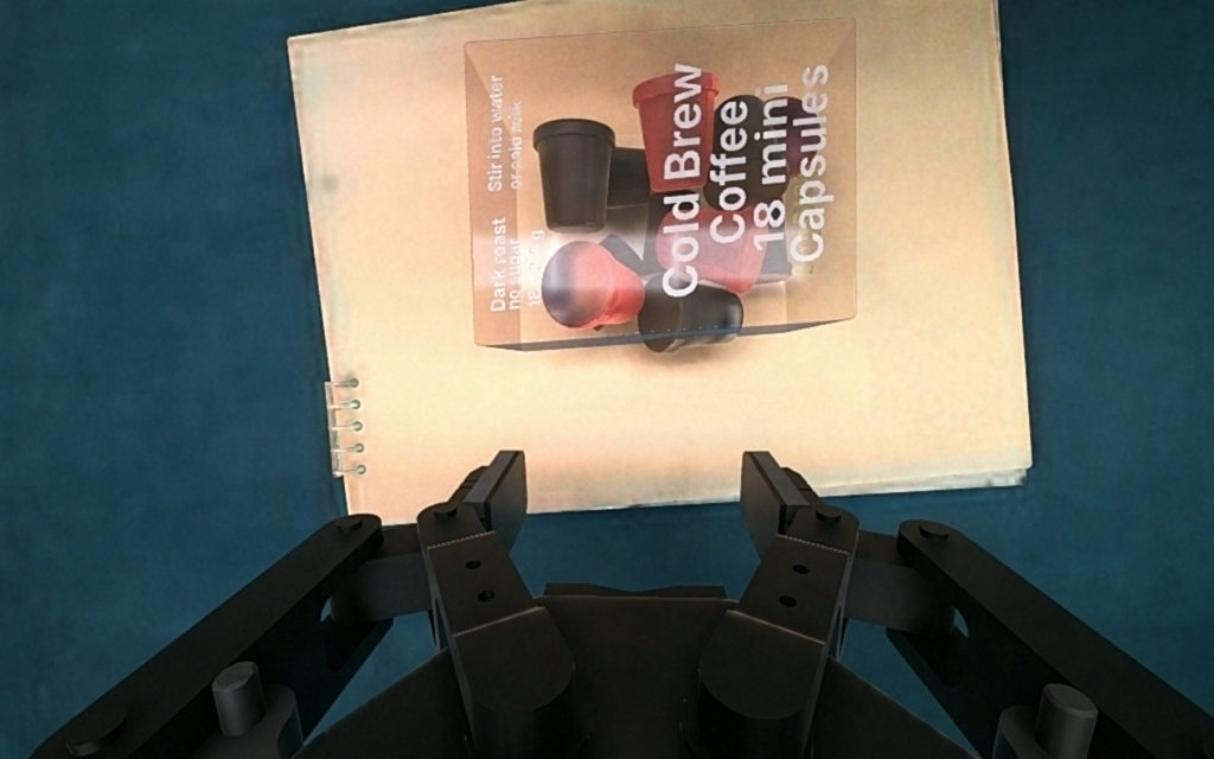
Question: Teleop here, how wide is the clear box at 600,203 so I can set the jaws (inches)? Roughly is fine. Leave out the unit.
Answer: 4

Question: distance camera the clear box at 600,203
In inches, please. Roughly is fine. Leave out the unit.
Answer: 6

